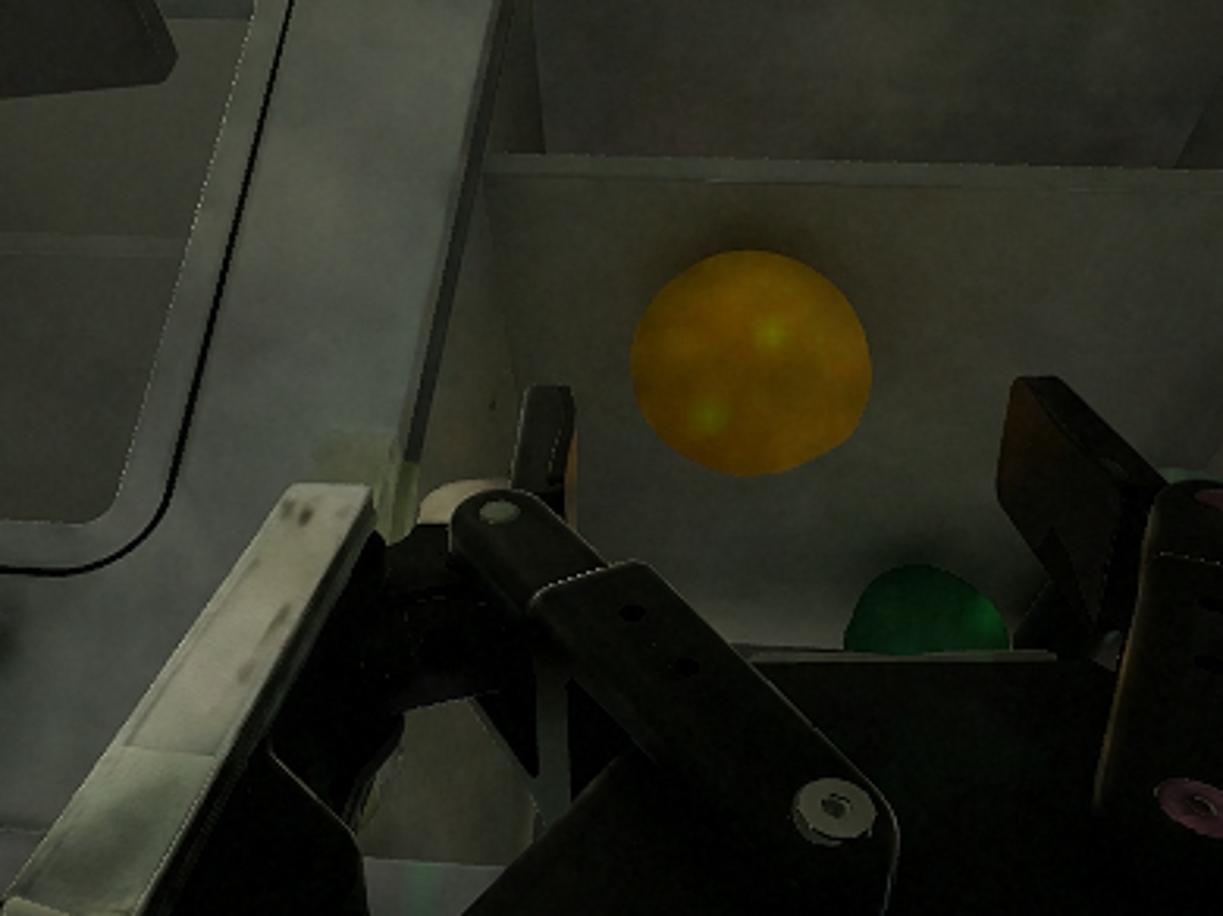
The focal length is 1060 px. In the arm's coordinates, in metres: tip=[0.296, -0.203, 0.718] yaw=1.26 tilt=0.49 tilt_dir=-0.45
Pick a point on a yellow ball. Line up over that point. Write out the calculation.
Yellow ball: at (735, 359)
Going straight down, the gripper lands: above the image
Gap right in the image ≈ 0.000 m
Gap up in the image ≈ -0.067 m
Image right, in the arm's axes = (cos(yaw), sin(yaw)) = (cos(1.26), sin(1.26)) = (0.306, 0.952)
Image up, in the arm's axes = (-sin(yaw), cos(yaw)) = (-0.952, 0.306)
Move = gap right · image right + gap up · image up = 0.000 · (0.306, 0.952) + (-0.067) · (-0.952, 0.306) = (0.064, -0.021) m
Goal = tip + move = (0.296, -0.203) + (0.064, -0.021) = (0.360, -0.224) m
Distance to move = √(0.064² + (-0.021)²) = 0.067 m
Lined up before moving (within 0.02 m)? 0.067 ≥ 0.02, so no
